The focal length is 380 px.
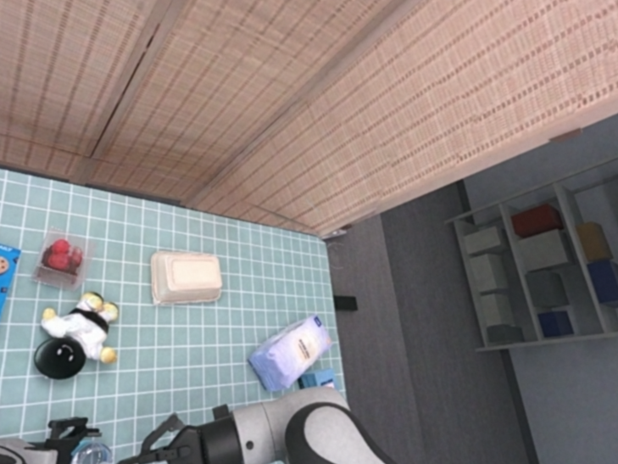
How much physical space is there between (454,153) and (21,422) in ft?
3.79

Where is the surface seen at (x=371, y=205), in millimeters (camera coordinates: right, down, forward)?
(204, -84, 1295)

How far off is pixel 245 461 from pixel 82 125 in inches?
46.75

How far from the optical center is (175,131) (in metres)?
1.34

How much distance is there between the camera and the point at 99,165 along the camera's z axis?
4.782ft

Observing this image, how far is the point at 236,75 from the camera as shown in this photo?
3.722 feet

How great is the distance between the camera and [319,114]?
1261 millimetres

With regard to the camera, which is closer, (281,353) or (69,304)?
(69,304)

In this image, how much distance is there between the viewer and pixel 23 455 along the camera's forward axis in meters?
0.47

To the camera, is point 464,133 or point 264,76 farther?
point 264,76

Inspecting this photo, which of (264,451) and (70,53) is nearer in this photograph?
(264,451)

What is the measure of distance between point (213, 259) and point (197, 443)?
0.48 meters

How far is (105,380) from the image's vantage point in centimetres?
74.2

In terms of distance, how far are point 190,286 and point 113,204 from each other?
26.6 cm

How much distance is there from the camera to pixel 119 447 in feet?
2.35

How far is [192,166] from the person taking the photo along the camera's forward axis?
1564 millimetres

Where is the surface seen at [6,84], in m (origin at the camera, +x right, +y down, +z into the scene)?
(-0.854, -0.411, 1.047)

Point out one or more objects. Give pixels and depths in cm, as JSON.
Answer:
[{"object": "beige plastic food box", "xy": [186, 285], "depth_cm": 87.4}, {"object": "purple tissue pack", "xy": [295, 342], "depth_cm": 96.4}, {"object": "clear plastic box", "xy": [69, 259], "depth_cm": 68.2}]
